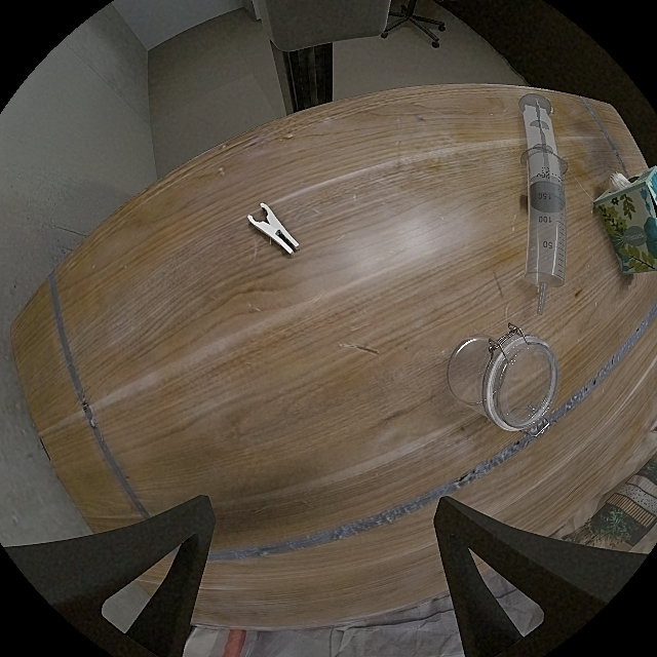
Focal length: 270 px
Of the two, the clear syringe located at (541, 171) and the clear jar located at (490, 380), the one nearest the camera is the clear jar.
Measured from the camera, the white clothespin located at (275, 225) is twenty-four centimetres away.
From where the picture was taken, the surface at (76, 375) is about twenty-six centimetres away.
